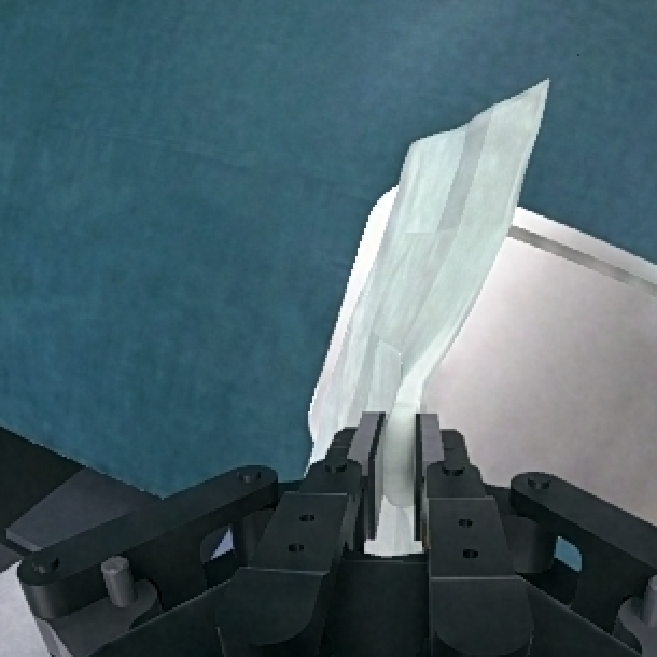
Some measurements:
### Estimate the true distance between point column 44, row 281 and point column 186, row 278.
approx. 11.6 cm

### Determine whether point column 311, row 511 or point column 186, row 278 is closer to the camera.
point column 311, row 511

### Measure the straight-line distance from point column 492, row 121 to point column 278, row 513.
approx. 16.0 cm

